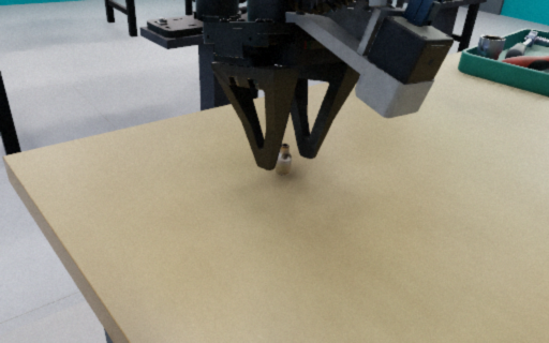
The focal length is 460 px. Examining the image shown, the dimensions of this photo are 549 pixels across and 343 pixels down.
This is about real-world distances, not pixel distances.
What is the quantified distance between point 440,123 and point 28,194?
1.206ft

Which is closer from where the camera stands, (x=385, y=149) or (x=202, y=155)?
(x=202, y=155)

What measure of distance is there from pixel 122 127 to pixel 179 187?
6.179 feet

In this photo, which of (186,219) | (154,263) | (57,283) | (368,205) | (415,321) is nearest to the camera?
(415,321)

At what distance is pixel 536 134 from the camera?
0.445 m

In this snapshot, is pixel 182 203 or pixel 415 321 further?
pixel 182 203

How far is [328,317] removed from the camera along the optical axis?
23.3 centimetres

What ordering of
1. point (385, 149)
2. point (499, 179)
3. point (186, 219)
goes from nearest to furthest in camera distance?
point (186, 219)
point (499, 179)
point (385, 149)

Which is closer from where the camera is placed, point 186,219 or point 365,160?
point 186,219

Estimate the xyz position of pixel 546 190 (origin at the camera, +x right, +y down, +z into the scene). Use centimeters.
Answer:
(21.1, 1.5, 35.4)

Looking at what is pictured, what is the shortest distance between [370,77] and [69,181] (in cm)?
22.3

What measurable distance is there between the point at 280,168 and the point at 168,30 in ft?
1.134

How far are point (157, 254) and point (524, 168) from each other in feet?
1.002

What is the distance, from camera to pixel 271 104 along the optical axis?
287 millimetres

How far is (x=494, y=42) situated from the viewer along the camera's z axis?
1.936 feet

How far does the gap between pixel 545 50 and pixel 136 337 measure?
0.746 meters

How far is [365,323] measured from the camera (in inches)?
9.10

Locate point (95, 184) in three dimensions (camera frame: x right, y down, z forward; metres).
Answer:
(-0.128, 0.010, 0.327)

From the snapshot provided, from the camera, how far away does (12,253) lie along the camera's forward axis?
4.373 ft

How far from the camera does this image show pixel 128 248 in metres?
0.270

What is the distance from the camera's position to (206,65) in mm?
702

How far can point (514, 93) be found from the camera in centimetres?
54.5

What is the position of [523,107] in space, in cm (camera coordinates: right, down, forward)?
(27.6, -7.1, 50.6)
